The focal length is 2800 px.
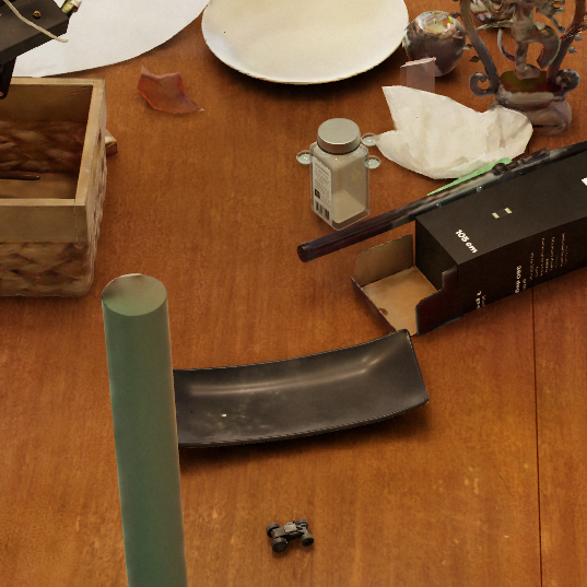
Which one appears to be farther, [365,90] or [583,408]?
[365,90]

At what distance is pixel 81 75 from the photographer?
2.949 meters

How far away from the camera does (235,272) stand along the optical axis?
8.906 feet

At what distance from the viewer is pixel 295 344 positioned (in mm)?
2638

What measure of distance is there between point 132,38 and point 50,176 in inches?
9.48

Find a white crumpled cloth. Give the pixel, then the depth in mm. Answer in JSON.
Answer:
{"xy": [431, 147], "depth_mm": 2807}

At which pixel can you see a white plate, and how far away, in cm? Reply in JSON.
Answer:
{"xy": [321, 6], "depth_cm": 302.0}

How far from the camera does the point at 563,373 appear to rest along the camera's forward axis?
2.599 metres

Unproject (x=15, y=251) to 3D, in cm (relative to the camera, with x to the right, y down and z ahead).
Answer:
(-26.3, -3.9, 265.8)

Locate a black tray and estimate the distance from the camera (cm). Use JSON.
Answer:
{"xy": [344, 400], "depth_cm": 256.7}

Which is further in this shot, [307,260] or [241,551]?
[307,260]

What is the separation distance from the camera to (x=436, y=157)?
2804 millimetres

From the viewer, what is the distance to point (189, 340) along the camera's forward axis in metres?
2.646

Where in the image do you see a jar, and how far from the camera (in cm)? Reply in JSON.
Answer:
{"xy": [331, 198], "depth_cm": 272.9}

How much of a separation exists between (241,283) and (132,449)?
117.9 cm

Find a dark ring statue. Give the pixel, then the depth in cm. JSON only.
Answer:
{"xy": [551, 95], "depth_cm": 282.7}

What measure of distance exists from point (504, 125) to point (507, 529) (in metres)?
0.533

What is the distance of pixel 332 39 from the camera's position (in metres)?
2.975

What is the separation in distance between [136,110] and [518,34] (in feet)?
1.349

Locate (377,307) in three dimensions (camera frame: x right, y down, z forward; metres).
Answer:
(0.079, 0.013, 2.640)

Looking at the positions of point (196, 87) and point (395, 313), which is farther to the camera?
point (196, 87)

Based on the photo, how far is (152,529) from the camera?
1.568 m
